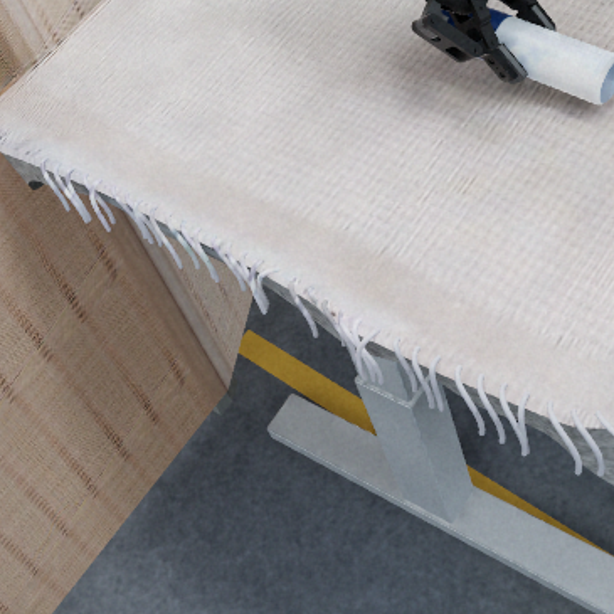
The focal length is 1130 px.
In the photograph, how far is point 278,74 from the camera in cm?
108.1

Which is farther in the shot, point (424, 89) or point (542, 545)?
point (542, 545)

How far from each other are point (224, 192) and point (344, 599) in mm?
752

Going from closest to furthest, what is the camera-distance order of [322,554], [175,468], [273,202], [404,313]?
[404,313] → [273,202] → [322,554] → [175,468]

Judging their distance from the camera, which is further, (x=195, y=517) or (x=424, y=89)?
(x=195, y=517)

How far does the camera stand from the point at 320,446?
5.452 ft

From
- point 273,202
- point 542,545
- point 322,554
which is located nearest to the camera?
point 273,202

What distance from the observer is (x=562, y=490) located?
1571 millimetres

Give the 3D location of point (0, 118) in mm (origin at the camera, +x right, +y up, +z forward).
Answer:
(-316, 194, 1145)

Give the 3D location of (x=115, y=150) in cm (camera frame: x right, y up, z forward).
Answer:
(-18.5, 15.1, 107.7)

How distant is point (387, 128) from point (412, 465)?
0.57 m

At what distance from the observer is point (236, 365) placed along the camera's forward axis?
5.944 feet

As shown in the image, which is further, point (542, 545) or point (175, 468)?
point (175, 468)

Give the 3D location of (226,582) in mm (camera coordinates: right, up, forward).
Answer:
(-115, -388, 1614)

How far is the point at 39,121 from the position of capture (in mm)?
1127

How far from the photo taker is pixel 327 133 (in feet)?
3.35

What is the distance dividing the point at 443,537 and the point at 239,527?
29.5 cm

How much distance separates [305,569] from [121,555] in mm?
281

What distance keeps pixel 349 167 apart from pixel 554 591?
0.76 metres

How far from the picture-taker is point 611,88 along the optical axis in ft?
3.09

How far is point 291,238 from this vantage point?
964 millimetres

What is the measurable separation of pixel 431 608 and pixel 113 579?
1.526ft

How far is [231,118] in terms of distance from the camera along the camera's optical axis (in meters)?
1.06
